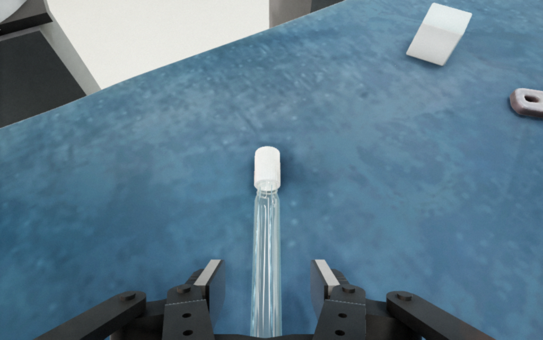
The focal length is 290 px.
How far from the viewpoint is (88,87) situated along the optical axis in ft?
1.440

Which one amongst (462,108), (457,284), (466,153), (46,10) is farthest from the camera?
(46,10)

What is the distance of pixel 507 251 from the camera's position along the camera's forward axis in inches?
7.56

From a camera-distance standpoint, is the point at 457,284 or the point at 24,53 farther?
the point at 24,53

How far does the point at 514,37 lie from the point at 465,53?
6.7 cm

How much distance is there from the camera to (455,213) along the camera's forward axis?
0.206m

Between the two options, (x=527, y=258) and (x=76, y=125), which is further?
(x=76, y=125)

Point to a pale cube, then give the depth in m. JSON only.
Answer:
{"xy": [430, 43], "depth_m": 0.275}

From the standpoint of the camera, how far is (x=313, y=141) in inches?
9.38

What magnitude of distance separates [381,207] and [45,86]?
1.348ft

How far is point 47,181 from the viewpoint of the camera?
21.8 centimetres

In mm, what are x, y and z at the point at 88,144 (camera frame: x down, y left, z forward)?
(-20, 147, 236)

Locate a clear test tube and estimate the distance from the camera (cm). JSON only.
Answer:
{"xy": [264, 316], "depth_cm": 15.6}

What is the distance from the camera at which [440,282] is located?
0.182 m

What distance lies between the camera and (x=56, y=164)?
22.6cm

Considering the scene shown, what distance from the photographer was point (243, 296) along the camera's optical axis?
17.8 centimetres

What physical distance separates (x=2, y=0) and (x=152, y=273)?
33.9cm

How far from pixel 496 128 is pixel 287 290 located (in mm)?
220

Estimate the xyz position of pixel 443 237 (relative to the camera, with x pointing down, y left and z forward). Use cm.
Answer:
(4.5, -11.5, 19.7)
